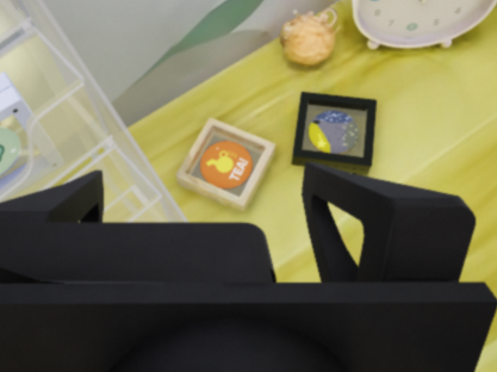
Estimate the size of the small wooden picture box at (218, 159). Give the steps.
True size ≈ 6.9 cm
Endpoints: (192, 146), (260, 181)
Size in pixels = √((260 - 192)² + (181 - 146)²) = 76 px
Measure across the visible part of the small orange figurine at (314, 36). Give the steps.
True size ≈ 5.1 cm
Endpoints: (280, 39), (334, 35)
Size in pixels = √((334 - 280)² + (39 - 35)²) = 54 px
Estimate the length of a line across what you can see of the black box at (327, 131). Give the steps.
True size ≈ 6.7 cm
Endpoints: (297, 127), (374, 137)
Size in pixels = √((374 - 297)² + (137 - 127)²) = 78 px
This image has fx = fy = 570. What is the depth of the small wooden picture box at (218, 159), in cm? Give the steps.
Depth = focal length · true size / size in pixels = 570 · 6.9 / 76 = 51.8 cm
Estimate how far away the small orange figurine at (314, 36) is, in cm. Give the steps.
Depth = focal length · true size / size in pixels = 570 · 5.1 / 54 = 53.8 cm
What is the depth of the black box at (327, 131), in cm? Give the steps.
Depth = focal length · true size / size in pixels = 570 · 6.7 / 78 = 49.0 cm
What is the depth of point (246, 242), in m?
0.126
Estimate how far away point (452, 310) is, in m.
0.110
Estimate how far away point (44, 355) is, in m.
0.115
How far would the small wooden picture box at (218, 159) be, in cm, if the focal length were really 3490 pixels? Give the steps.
Depth = focal length · true size / size in pixels = 3490 · 6.9 / 76 = 316.9 cm
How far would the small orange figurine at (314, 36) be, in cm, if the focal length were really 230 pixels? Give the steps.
Depth = focal length · true size / size in pixels = 230 · 5.1 / 54 = 21.7 cm
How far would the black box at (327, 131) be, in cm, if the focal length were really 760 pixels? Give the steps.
Depth = focal length · true size / size in pixels = 760 · 6.7 / 78 = 65.3 cm
